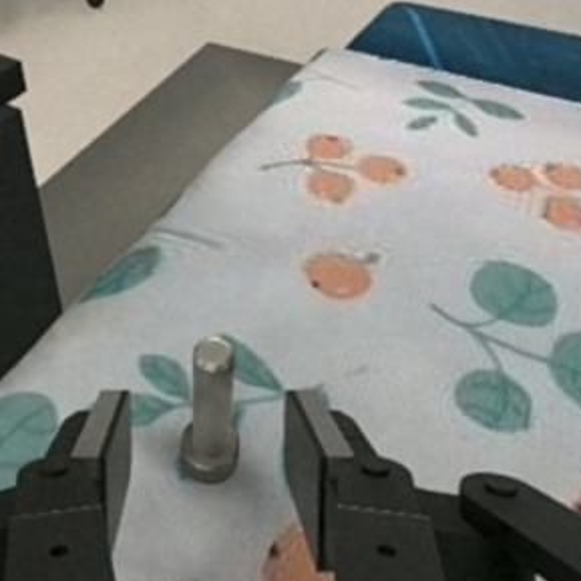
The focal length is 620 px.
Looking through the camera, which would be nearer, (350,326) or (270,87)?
(350,326)

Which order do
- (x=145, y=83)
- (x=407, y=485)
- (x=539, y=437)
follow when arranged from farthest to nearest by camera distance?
(x=145, y=83)
(x=539, y=437)
(x=407, y=485)

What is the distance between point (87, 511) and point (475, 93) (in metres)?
0.31

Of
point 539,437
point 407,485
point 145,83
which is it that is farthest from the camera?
point 145,83

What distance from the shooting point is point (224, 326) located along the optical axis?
210 mm

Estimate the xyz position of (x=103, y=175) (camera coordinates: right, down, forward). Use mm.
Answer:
(-414, -255, 1310)

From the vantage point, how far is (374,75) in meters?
0.34

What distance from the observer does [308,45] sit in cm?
182.6

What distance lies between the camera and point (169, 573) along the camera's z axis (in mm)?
157

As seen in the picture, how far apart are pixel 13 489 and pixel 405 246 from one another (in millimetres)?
177

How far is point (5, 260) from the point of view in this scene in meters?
0.33

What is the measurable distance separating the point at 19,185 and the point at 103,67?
1.49 meters

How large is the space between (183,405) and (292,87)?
20.1cm

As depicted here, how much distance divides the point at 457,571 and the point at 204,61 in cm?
176.8

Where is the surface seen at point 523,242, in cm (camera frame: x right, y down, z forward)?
(8.8, -2.1, 25.8)

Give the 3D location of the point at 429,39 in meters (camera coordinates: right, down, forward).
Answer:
(0.083, -0.156, 0.387)

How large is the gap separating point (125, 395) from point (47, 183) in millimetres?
1258

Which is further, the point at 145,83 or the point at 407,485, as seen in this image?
the point at 145,83

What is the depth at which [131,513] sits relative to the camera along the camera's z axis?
164 millimetres

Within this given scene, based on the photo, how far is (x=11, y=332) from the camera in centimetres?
36.2

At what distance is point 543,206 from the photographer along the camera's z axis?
0.905 ft

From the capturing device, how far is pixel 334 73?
34.0cm
